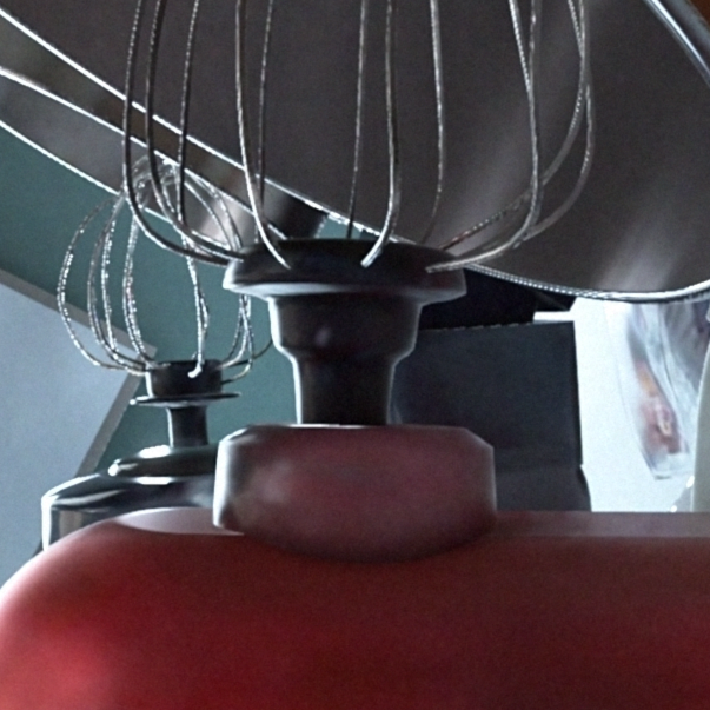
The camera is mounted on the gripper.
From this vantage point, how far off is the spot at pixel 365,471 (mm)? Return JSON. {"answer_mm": 176}
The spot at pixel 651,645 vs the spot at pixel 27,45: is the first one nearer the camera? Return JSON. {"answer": true}
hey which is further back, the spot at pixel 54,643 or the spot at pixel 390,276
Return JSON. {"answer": "spot at pixel 390,276"}
